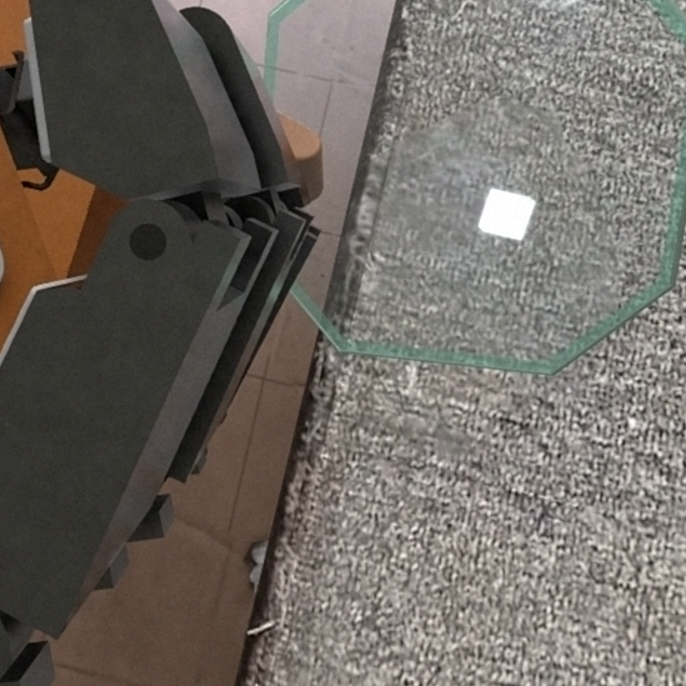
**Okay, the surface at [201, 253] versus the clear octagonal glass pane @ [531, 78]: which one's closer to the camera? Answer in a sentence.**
It's the surface at [201, 253].

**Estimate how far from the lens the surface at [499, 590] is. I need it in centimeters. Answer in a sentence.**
The camera is 21.4 cm from the surface at [499, 590].

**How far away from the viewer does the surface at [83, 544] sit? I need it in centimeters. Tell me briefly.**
Maybe 7.3 cm.

